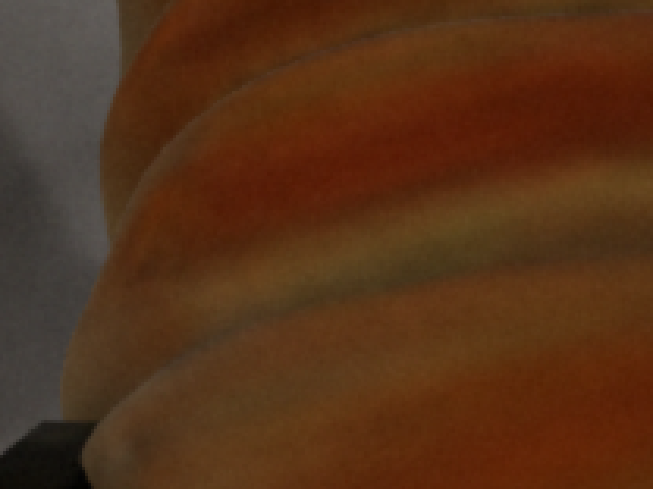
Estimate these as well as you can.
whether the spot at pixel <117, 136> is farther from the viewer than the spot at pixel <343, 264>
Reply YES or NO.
YES

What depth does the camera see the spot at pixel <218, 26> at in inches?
~3 in

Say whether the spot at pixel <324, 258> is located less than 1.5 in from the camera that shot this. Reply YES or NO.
NO

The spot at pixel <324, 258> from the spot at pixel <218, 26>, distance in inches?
~1 in

